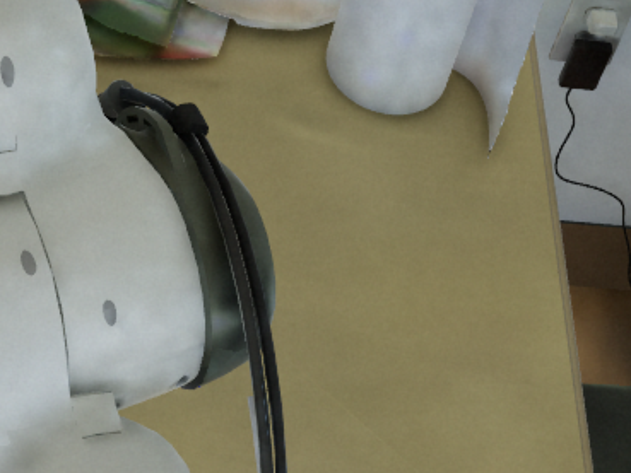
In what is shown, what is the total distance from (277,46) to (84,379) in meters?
1.140

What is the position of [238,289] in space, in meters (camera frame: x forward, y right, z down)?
(1.060, -0.032, 0.022)

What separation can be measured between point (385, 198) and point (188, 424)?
285 millimetres

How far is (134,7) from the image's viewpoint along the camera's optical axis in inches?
84.26

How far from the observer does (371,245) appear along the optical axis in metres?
2.069

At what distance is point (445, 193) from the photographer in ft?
6.947

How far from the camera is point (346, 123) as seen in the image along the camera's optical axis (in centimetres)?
214.0

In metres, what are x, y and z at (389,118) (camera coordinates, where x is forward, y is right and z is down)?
(2.153, 0.061, -0.099)

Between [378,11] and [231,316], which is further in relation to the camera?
[378,11]

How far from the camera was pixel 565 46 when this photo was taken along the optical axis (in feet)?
8.965

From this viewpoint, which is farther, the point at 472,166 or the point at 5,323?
the point at 472,166

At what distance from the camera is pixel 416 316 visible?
2035mm

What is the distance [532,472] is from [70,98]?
0.977 metres

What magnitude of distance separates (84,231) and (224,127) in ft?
3.477

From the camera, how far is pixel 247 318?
1.056 m

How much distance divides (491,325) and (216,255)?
99.2 centimetres

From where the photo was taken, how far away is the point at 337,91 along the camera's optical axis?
2160mm

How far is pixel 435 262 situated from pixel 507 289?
2.43 inches

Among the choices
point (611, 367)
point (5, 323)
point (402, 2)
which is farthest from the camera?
point (611, 367)

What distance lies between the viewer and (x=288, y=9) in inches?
85.44

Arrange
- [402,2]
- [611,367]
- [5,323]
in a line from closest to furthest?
[5,323] < [402,2] < [611,367]

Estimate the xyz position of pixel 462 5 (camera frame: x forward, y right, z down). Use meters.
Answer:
(2.067, 0.118, -0.185)
